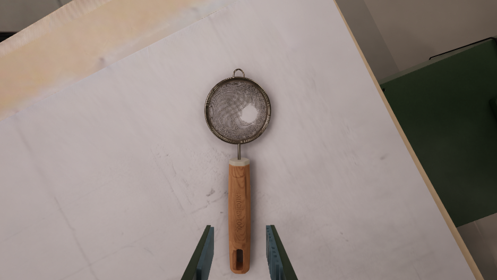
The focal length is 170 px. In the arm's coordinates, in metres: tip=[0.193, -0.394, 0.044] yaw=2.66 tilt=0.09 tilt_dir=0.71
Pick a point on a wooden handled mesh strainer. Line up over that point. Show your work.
Wooden handled mesh strainer: pixel (240, 206)
Going straight down, the gripper lands at: (241, 220)
Offset right in the picture: about -0.001 m
Offset up in the picture: about 0.015 m
Picture right, in the arm's axes = (cos(yaw), sin(yaw)) = (cos(2.66), sin(2.66)) = (-0.886, 0.463)
Picture up, in the arm's axes = (-sin(yaw), cos(yaw)) = (-0.463, -0.886)
Move = offset right * picture right + offset up * picture up = -0.001 * (-0.886, 0.463) + 0.015 * (-0.463, -0.886) = (-0.006, -0.014) m
New position = tip + move = (0.193, -0.394) + (-0.006, -0.014) = (0.187, -0.408) m
Length of the move = sqrt((-0.006)^2 + (-0.014)^2) = 0.015 m
Lined up before the move (within 0.02 m)? 0.015 < 0.02, so yes
